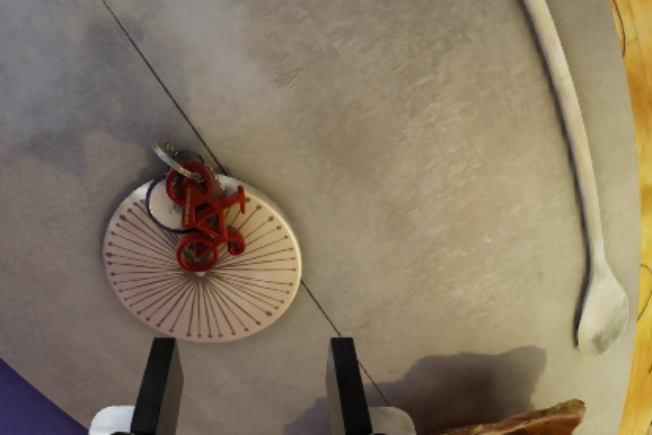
Is the red key chain at a distance of less than 2.4 in from the tips of the gripper fingers?
Options: Yes | No
Answer: No
Along the gripper's forward direction, how far do the fingertips have left to the long handled utensil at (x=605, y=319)?
Options: 2 in | 7 in | 3 in
Answer: 3 in
How far across, left or right, is the long handled utensil from the jaws?
Options: 10 in to the left | 10 in to the right
Answer: 10 in to the right
Estimate the distance between the fingertips and the surface at (x=194, y=314).
Options: 2 in | 4 in
Answer: 4 in
